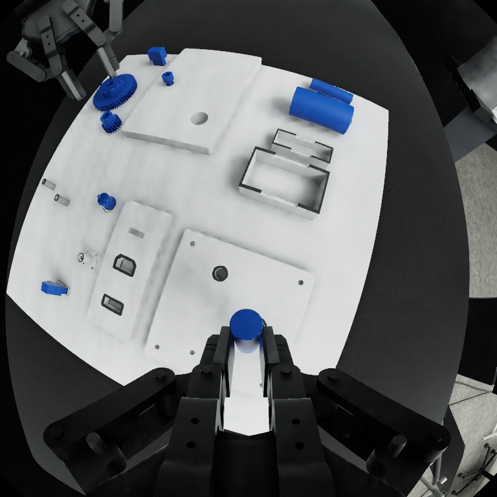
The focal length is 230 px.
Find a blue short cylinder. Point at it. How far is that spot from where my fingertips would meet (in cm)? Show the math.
Where the fingertips would meet: at (246, 346), depth ≈ 12.1 cm
Blue short cylinder: at (249, 319), depth ≈ 10.7 cm
Forward = object depth − fingertip depth = 10.7 − 12.1 = -1.4 cm
Right of the fingertips ≈ 0.1 cm
Down from the fingertips ≈ -2.1 cm
Total distance = √(forward² + right² + down²) = √((-1.4)² + 0.1² + (-2.1)²) = 2.5 cm
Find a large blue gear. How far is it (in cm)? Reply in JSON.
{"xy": [116, 91], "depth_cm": 20.2}
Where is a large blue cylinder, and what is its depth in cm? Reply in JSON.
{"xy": [318, 115], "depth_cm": 18.4}
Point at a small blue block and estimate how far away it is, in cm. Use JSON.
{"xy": [59, 290], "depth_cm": 16.7}
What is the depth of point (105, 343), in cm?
17.3
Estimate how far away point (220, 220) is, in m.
0.190
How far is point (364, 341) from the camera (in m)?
0.181
